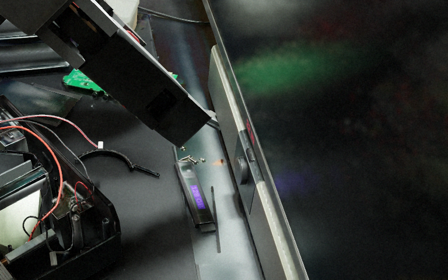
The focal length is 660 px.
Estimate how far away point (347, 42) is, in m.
0.354
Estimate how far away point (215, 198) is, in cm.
67.1
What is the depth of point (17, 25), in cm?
40.3
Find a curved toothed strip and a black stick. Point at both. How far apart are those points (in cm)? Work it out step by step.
Curved toothed strip: pixel (130, 165), depth ≈ 68.3 cm
Black stick: pixel (205, 227), depth ≈ 63.5 cm
Gap in the image plane ≈ 9.7 cm
Depth gap = 68.3 - 63.5 = 4.8 cm
Total distance = sqrt(gap in the image plane^2 + depth gap^2) = sqrt(9.7^2 + 4.8^2) = 10.8 cm
